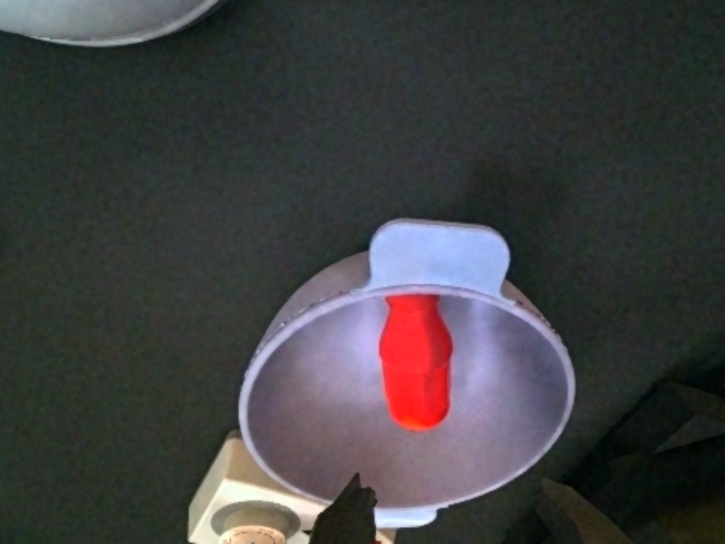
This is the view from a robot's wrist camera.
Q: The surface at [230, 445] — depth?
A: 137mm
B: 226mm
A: B
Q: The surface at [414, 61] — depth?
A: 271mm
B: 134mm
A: B
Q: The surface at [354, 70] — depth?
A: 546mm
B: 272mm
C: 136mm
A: C
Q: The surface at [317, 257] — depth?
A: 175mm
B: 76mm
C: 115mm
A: A
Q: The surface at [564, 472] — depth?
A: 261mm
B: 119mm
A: A
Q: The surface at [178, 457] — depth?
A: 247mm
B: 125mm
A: A
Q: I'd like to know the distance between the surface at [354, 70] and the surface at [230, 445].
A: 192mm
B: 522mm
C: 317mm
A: A
